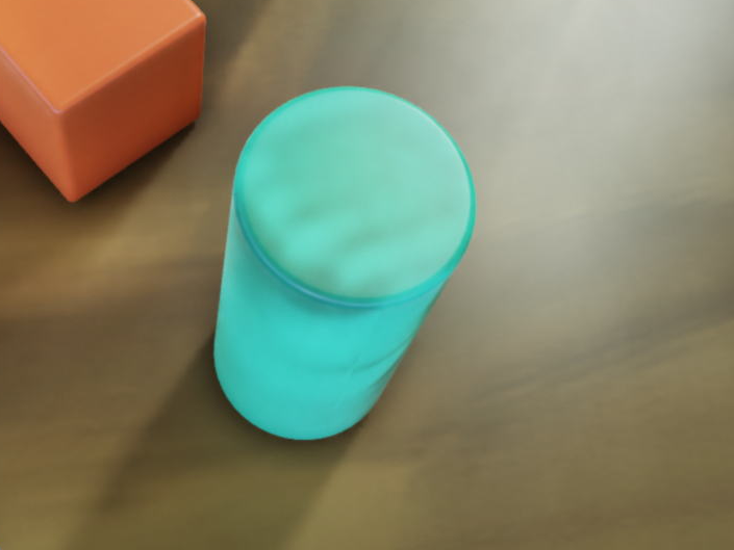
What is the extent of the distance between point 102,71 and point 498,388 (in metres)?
0.082

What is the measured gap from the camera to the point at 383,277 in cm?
13.7

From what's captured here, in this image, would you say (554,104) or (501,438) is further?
(554,104)

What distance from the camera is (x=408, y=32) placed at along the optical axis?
8.82 inches

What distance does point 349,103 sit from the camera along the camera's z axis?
0.474ft

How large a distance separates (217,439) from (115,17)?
6.7cm

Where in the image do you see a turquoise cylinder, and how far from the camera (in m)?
(338, 209), 0.139 m

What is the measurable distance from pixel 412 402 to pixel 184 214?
50mm

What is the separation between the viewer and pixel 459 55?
0.735ft

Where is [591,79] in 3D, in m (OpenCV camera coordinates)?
(0.042, -0.037, 0.226)

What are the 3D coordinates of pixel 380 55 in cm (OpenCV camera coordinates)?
(0.2, -4.0, 22.1)

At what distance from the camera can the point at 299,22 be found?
0.221 meters

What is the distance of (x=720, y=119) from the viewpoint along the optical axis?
22.8 cm

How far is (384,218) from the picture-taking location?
140 mm

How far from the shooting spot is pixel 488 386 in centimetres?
20.1

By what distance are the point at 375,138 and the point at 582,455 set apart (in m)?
0.080
